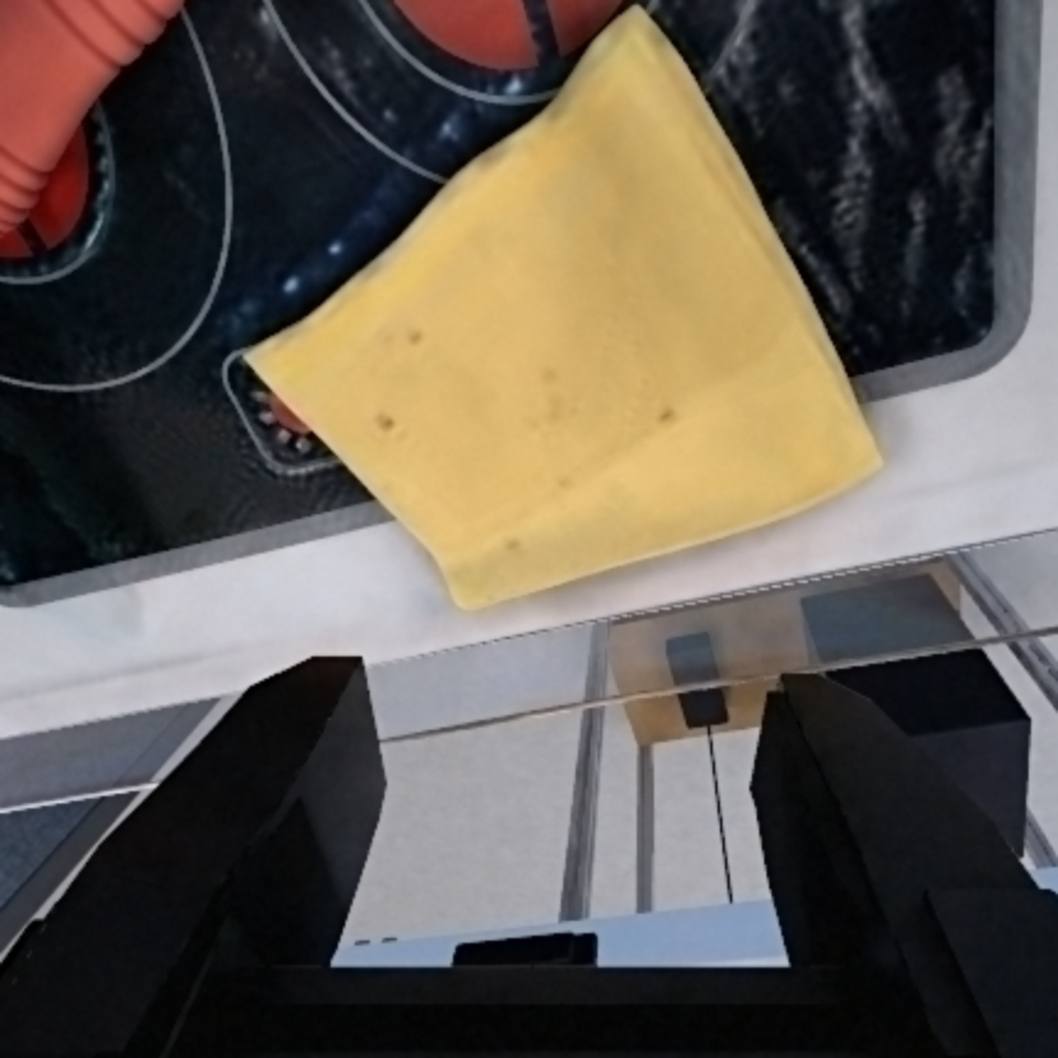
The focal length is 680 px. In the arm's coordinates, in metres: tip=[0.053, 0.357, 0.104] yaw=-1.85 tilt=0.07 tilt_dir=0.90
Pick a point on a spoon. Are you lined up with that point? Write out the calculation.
Spoon: pixel (30, 52)
Going straight down, the gripper lands at: (597, 493)
Offset right in the picture ≈ -0.093 m
Offset up in the picture ≈ 0.082 m
Picture right, in the arm's axes = (cos(yaw), sin(yaw)) = (cos(-1.85), sin(-1.85)) = (-0.276, -0.961)
Picture up, in the arm's axes = (-sin(yaw), cos(yaw)) = (0.961, -0.276)
Move = offset right * picture right + offset up * picture up = -0.093 * (-0.276, -0.961) + 0.082 * (0.961, -0.276) = (0.104, 0.067) m
Target = tip + move = (0.053, 0.357) + (0.104, 0.067) = (0.157, 0.424) m
Length of the move = sqrt(0.104^2 + 0.067^2) = 0.124 m
Lined up (within 0.02 m)? 0.124 >= 0.02, so no
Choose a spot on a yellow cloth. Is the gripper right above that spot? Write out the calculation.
Yellow cloth: pixel (662, 290)
Going straight down, the gripper lands at: (597, 493)
Offset right in the picture ≈ 0.013 m
Offset up in the picture ≈ 0.045 m
Picture right, in the arm's axes = (cos(yaw), sin(yaw)) = (cos(-1.85), sin(-1.85)) = (-0.276, -0.961)
Picture up, in the arm's axes = (-sin(yaw), cos(yaw)) = (0.961, -0.276)
Move = offset right * picture right + offset up * picture up = 0.013 * (-0.276, -0.961) + 0.045 * (0.961, -0.276) = (0.040, -0.025) m
Target = tip + move = (0.053, 0.357) + (0.040, -0.025) = (0.093, 0.332) m
Length of the move = sqrt(0.040^2 + (-0.025)^2) = 0.047 m
Lined up (within 0.02 m)? 0.047 >= 0.02, so no
